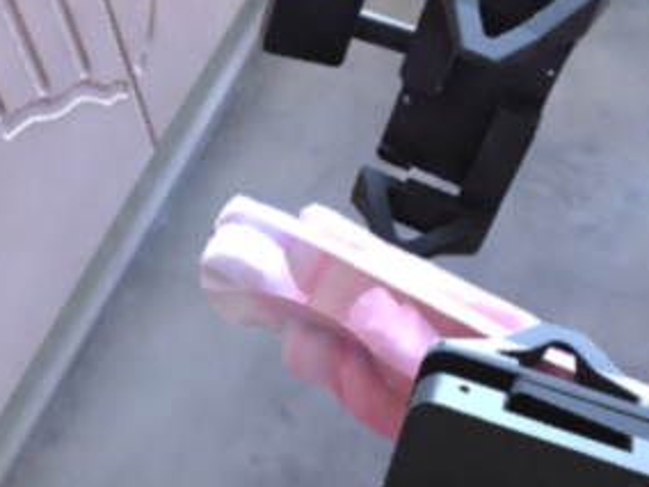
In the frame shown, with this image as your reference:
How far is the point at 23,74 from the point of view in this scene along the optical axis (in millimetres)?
653

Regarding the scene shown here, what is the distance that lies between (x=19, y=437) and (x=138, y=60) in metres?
0.303

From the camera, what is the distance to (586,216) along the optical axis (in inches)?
35.13

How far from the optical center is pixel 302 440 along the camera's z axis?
2.567 feet

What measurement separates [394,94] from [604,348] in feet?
1.106

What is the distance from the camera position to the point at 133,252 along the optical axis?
35.52 inches

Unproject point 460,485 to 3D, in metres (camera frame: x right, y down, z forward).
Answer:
(0.029, 0.052, 0.225)

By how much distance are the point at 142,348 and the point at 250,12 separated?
1.228 ft

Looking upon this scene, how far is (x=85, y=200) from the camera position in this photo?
2.467ft

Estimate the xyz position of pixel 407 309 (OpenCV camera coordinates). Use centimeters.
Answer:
(2.5, 2.0, 31.2)

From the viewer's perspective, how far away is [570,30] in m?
0.435

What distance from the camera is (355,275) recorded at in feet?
1.048

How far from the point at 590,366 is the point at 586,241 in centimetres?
60.7

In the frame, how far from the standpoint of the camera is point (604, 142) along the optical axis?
3.094ft

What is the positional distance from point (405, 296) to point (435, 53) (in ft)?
0.641

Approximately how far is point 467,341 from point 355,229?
79mm

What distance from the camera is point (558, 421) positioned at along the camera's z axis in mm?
238

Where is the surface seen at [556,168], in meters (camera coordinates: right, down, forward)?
(0.201, -0.065, 0.930)
